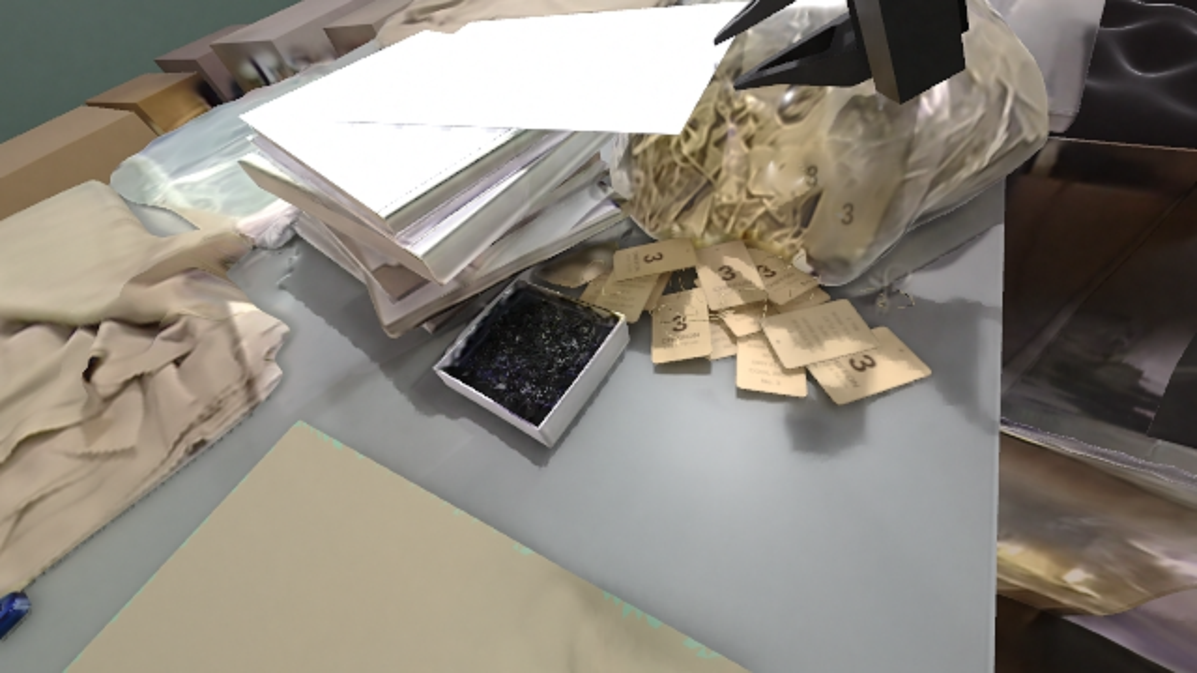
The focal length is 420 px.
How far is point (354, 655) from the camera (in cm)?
20.8
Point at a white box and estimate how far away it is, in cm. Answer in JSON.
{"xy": [591, 376], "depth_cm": 27.9}
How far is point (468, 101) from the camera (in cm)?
30.7
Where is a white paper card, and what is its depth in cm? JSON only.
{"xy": [575, 68], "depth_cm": 31.2}
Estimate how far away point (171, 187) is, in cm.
61.4
